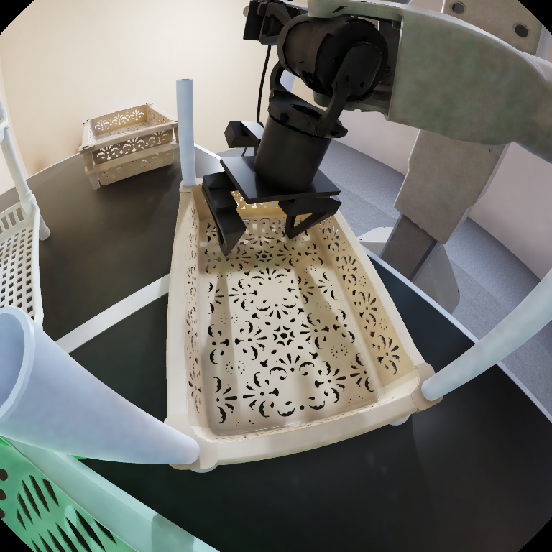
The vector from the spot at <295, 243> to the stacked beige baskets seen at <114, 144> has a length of 35.8cm.
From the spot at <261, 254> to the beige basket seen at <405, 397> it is 21.7cm.
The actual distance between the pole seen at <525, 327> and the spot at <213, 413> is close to 21.4cm.
